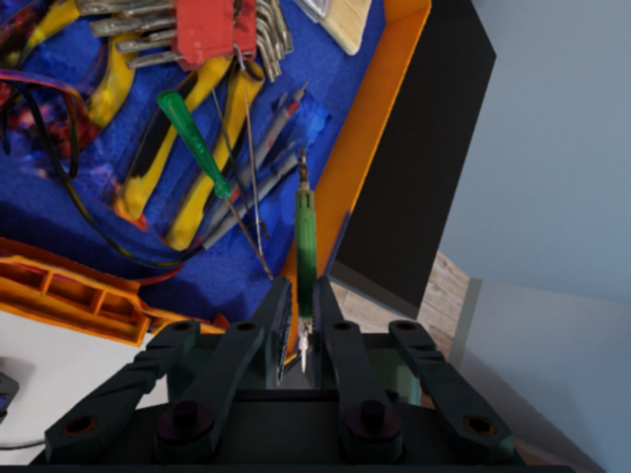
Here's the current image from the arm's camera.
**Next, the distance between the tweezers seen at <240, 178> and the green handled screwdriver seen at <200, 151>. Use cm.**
about 4 cm

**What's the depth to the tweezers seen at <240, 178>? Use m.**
about 0.24 m

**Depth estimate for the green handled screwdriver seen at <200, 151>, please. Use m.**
about 0.22 m

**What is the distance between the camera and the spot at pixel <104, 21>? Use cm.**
about 18 cm

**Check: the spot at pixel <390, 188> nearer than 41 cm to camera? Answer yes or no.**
no

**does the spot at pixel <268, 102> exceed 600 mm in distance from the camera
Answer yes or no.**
no

